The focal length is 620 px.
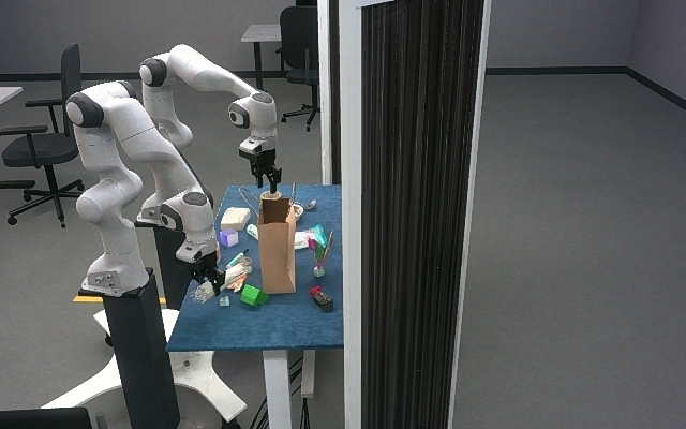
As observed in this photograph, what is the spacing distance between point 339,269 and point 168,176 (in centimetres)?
80.7

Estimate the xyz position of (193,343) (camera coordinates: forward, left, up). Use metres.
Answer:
(1.884, 0.457, -0.394)

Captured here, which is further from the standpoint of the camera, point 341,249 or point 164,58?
point 341,249

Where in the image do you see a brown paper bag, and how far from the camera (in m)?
(273, 271), 2.085 m

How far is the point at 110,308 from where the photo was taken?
215.3cm

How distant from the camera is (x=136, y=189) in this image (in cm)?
206.2

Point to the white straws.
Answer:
(236,271)

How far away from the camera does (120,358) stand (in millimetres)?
2256

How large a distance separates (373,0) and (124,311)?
1.489 m

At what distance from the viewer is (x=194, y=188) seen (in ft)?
6.269

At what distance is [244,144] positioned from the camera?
6.763ft

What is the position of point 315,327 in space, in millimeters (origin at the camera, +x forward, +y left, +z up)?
(1949, 86, -357)

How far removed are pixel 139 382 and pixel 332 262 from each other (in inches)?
33.37

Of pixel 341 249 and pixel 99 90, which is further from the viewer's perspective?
pixel 341 249

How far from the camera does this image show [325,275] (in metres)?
2.220

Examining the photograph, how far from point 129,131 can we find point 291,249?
0.642 meters

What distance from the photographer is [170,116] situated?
2391mm

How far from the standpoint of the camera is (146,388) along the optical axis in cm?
231.4

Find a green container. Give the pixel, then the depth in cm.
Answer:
(249,297), 204.0 cm

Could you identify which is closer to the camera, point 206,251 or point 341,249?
point 206,251
